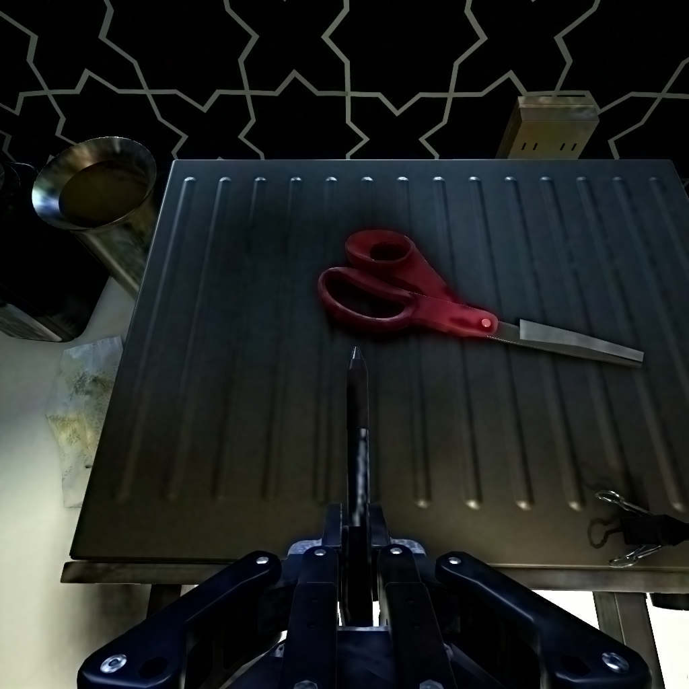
[INFO] the spot at (525, 177) distance from lens: 33 cm.
[INFO] the spot at (208, 406) depth (from camera): 26 cm.
[INFO] farthest of the black binder clip located at (673, 532) and the red scissors located at (446, 307): The red scissors.
[INFO] the spot at (630, 663) depth (from camera): 9 cm.
[INFO] farther item, the spot at (86, 156) vs the spot at (348, 546): The spot at (86, 156).
[INFO] distance camera to the spot at (70, 355): 55 cm.
[INFO] depth at the spot at (118, 62): 42 cm.
